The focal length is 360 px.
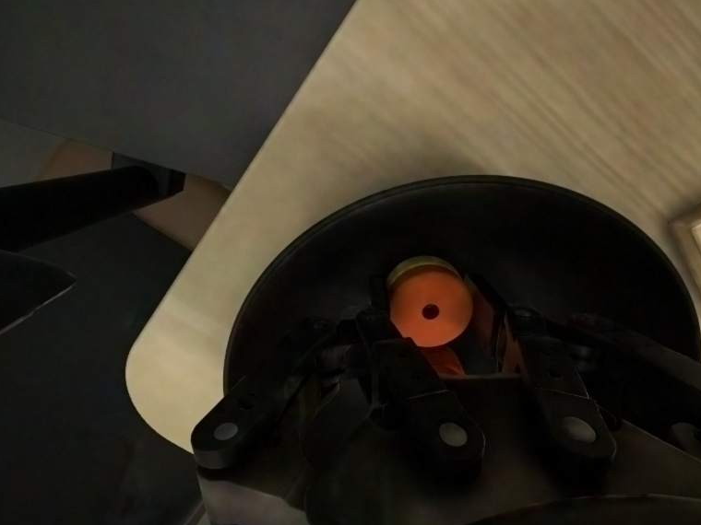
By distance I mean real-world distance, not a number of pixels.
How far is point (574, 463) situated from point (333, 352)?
0.07m

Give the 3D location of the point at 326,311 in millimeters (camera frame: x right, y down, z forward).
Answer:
(-13, 26, 188)

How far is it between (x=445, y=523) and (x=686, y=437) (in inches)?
2.57

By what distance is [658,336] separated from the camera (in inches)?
5.27

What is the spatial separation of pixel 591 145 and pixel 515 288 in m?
0.07

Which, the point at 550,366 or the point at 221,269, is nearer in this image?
the point at 550,366

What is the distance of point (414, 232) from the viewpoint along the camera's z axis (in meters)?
0.17

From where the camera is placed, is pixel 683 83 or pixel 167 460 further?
pixel 167 460

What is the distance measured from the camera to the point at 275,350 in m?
0.11

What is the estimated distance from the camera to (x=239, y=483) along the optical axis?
0.07 m

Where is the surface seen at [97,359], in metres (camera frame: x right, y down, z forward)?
(-0.269, 0.103, 0.385)

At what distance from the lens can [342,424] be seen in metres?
0.20

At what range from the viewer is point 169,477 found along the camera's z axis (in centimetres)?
38.5

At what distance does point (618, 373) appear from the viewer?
106mm

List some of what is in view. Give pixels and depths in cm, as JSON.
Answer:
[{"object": "yellowish disc", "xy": [402, 268], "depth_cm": 16.1}, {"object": "red disc", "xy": [431, 356], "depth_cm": 17.9}]

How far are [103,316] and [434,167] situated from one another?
0.40 meters

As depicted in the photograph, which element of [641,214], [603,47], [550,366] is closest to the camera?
[550,366]

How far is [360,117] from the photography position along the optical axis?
0.526 ft
